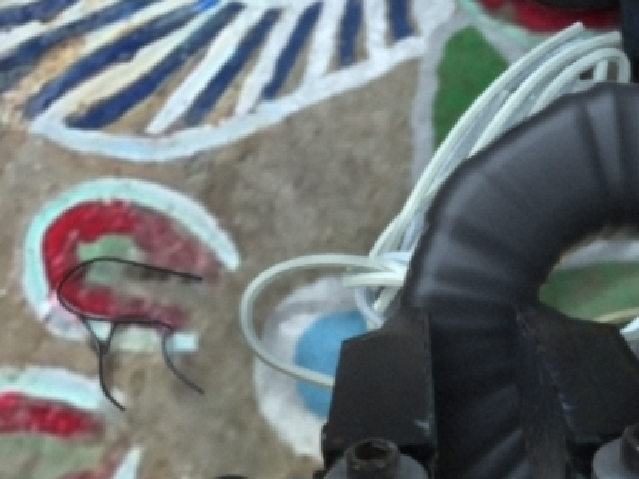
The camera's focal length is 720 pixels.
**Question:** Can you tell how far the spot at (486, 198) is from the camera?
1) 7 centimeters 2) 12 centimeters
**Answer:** 2)

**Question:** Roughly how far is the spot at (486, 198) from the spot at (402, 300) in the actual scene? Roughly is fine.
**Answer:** 2 centimeters

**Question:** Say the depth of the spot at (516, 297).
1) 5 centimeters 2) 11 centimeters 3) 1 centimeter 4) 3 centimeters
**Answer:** 2)

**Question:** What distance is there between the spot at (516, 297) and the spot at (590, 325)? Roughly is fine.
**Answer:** 2 centimeters

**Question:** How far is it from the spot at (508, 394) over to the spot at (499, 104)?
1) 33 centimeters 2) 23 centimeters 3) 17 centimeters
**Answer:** 3)

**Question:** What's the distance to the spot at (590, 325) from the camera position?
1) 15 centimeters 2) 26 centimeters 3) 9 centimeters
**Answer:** 3)

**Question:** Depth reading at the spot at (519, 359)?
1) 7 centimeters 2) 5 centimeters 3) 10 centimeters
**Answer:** 3)

